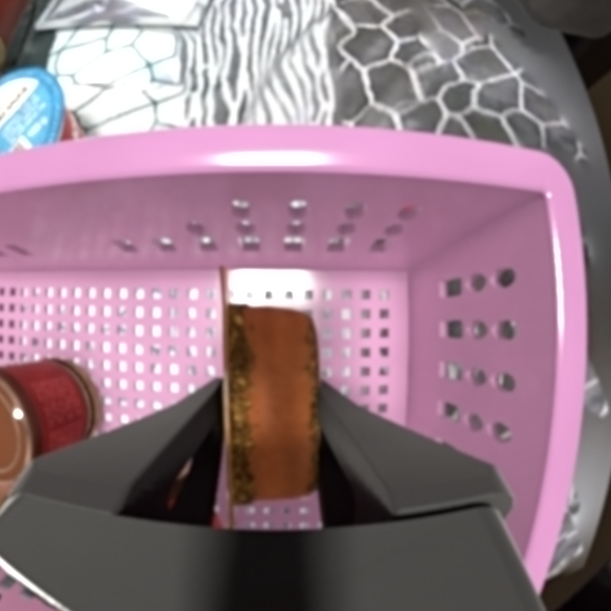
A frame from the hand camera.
Q: How far from the camera would you say the spot at pixel x=222, y=413 is, in cm? Just the number.
A: 11.2
Q: For this image, determine the depth of the orange-brown block @ x=254, y=337. (in cm) Just the number.
A: 10.1
Q: Give the 3D distance separating the pink plastic basket @ x=445, y=218 and the orange-brown block @ x=254, y=337. (in cm) Just the number.
A: 6.7
